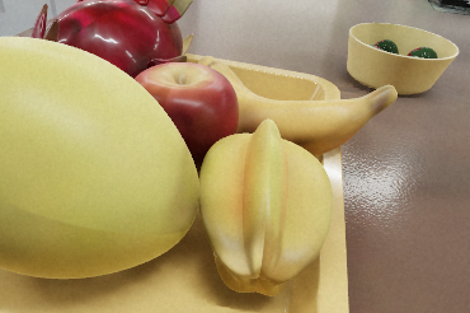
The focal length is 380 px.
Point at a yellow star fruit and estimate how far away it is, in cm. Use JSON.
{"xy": [255, 201], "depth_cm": 18.0}
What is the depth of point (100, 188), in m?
0.148
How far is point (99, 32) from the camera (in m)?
0.259
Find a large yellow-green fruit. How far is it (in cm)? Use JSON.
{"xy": [29, 152], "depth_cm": 13.7}
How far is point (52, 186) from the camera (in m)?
0.140
